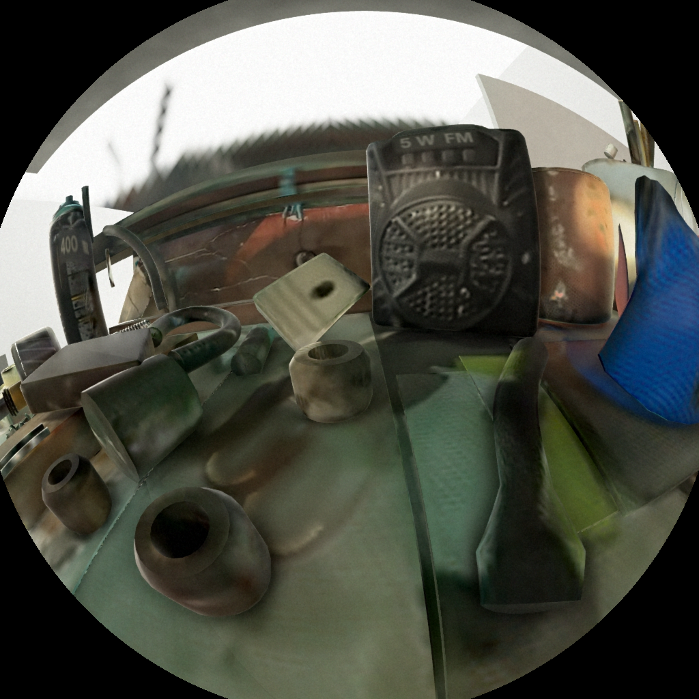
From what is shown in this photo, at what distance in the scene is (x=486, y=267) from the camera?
111 millimetres

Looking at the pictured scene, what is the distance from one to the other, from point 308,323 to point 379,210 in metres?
0.083

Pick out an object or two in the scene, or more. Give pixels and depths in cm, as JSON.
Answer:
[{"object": "black speaker", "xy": [436, 212], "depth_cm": 11.5}, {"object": "dark handle", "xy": [527, 532], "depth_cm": 2.5}, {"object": "bushing", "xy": [319, 366], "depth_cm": 6.4}, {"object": "dark rectangular block", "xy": [122, 373], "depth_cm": 4.6}, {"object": "blue curved shell", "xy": [628, 347], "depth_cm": 4.2}, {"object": "spray paint can", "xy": [74, 284], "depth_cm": 16.4}]

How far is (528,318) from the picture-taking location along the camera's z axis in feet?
0.348

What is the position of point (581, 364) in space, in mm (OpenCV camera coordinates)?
(96, 6, 75)

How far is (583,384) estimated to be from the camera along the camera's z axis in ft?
0.205

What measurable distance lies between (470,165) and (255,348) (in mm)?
141

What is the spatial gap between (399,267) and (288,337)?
0.245ft

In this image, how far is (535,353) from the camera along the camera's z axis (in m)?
0.073

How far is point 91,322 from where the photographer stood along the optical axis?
19.3cm

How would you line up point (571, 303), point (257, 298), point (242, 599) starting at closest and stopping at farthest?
point (242, 599)
point (257, 298)
point (571, 303)

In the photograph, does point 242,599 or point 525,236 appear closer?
point 242,599

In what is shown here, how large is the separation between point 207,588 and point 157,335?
0.342 ft

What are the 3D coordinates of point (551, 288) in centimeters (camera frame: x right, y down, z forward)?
(13.2, -4.0, 12.7)

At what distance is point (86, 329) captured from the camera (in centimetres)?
18.6

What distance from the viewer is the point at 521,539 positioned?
0.079 feet

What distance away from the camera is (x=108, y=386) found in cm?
4.0

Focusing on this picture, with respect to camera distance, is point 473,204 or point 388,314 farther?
point 388,314
